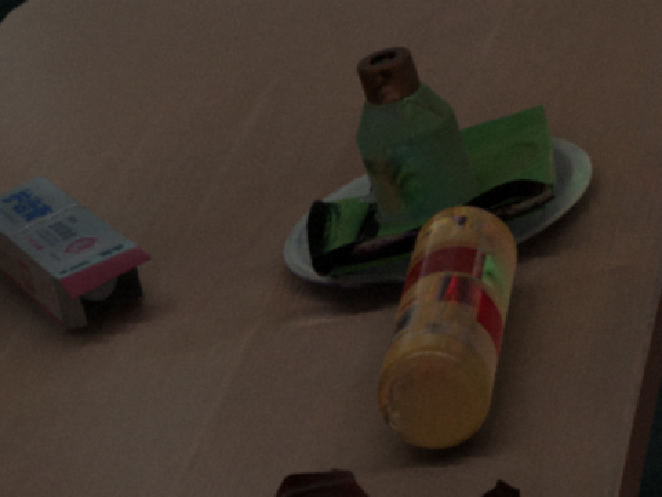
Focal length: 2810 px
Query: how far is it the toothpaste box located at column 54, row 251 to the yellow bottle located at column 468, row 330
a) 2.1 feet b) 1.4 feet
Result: b) 1.4 feet
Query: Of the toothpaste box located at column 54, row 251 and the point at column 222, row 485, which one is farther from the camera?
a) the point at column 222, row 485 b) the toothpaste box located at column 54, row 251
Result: b) the toothpaste box located at column 54, row 251
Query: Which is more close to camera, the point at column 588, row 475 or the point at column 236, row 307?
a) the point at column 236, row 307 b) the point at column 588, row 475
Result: b) the point at column 588, row 475
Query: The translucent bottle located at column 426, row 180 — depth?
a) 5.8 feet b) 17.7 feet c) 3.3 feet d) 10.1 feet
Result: a) 5.8 feet
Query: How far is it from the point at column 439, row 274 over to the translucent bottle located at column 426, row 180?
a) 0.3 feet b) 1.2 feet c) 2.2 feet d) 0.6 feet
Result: d) 0.6 feet
